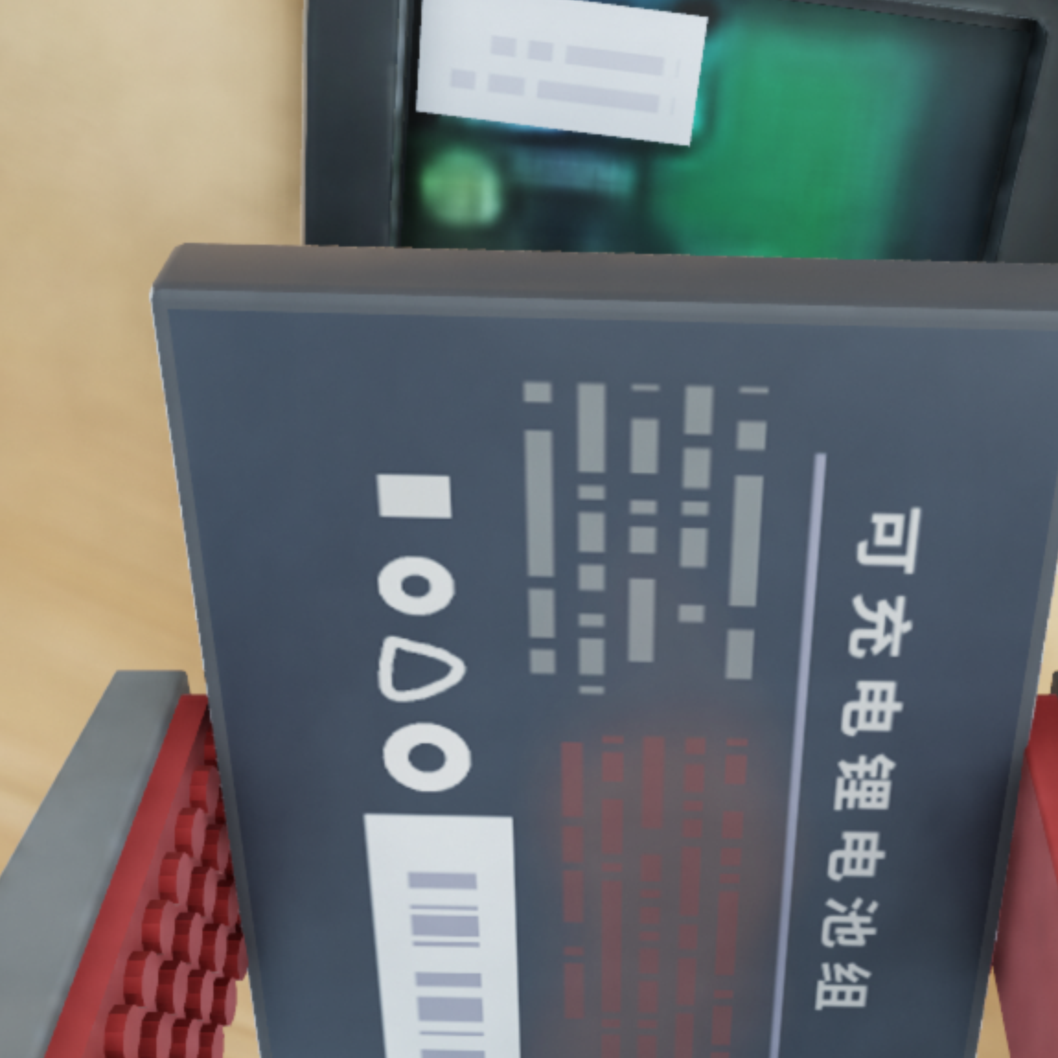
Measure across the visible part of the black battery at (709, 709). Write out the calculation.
Physical size ≈ 5.2 cm
Endpoints: (208, 697), (1033, 717)
Apparent size = √((1033 − 208)² + (717 − 697)²) = 825 px
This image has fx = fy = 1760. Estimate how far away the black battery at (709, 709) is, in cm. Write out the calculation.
Depth = focal length × physical size ÷ apparent size = 1760 × 5.2 ÷ 825 = 11.1 cm
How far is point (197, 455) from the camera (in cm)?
10.1
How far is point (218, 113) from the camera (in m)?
0.17
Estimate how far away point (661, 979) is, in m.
0.12
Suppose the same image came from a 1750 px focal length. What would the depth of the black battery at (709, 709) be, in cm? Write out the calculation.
Depth = focal length × physical size ÷ apparent size = 1750 × 5.2 ÷ 825 = 11.0 cm
